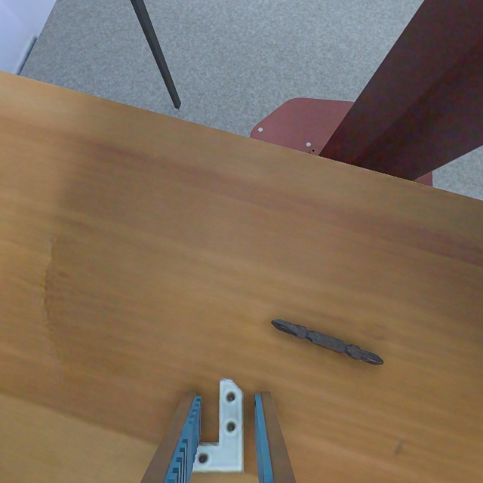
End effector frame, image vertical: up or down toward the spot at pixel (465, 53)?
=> up
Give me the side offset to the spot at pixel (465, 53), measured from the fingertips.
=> right: 20.2 centimetres
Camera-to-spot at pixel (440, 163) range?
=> around 32.0 centimetres
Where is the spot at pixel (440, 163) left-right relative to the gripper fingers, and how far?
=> right: 31.7 centimetres
